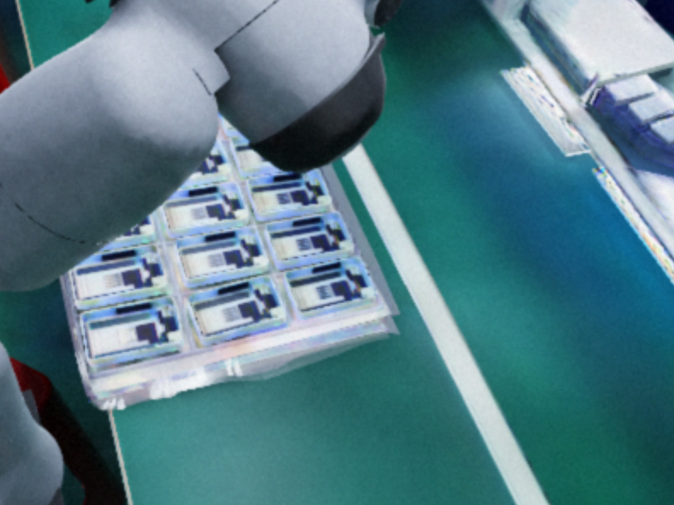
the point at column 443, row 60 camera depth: 1475 millimeters
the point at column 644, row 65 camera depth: 1440 millimeters
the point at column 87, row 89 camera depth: 453 millimeters
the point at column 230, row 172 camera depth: 1161 millimeters
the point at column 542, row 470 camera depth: 991 millimeters
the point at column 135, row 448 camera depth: 940 millimeters
